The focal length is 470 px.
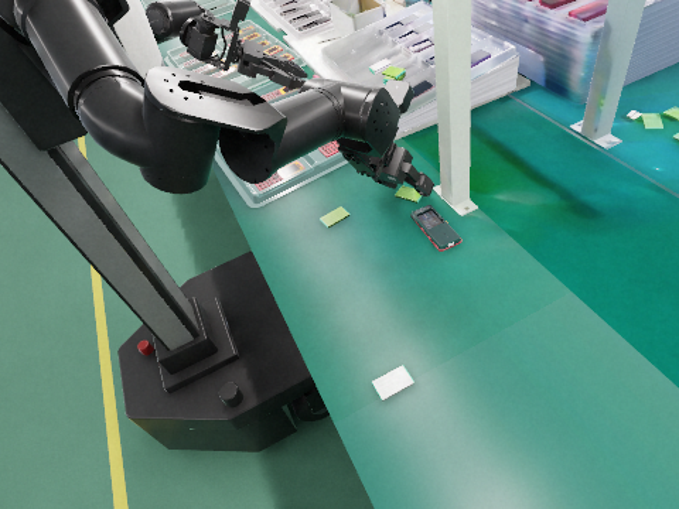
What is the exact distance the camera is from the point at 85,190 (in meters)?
0.950

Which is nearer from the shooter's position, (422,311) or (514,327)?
(514,327)

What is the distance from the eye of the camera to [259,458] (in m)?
1.479

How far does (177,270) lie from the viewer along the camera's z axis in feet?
6.992

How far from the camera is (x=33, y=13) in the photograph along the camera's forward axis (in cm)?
53.9

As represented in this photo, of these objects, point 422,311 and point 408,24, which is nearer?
point 422,311

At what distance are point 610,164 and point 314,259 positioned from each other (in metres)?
0.633

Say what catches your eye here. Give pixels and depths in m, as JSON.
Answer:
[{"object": "white battery", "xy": [392, 388], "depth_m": 0.702}, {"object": "metal post", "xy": [456, 72], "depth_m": 0.744}]

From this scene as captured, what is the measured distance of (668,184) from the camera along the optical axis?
87.2 centimetres

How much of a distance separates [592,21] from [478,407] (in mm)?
873

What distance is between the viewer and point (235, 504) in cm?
140.3

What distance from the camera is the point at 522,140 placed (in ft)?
3.427

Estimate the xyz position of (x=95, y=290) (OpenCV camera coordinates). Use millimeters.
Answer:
(-1088, 161, 2148)

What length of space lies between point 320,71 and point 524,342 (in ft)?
3.457

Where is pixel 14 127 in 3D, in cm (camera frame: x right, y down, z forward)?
(-55.6, -21.8, 83.1)

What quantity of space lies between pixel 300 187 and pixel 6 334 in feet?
5.680

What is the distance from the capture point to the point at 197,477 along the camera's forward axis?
4.858 feet

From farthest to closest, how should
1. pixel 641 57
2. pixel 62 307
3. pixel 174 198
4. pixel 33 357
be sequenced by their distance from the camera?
pixel 174 198 → pixel 62 307 → pixel 33 357 → pixel 641 57
